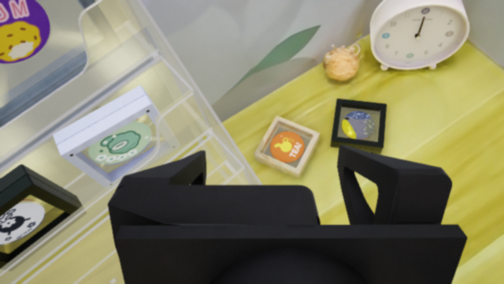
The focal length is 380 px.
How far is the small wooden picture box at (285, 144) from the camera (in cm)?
51.4
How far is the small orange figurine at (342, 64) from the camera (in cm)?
52.8
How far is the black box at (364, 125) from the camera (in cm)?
50.9
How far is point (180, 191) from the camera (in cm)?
13.1
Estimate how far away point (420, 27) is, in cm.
49.3
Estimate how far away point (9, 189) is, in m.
0.237
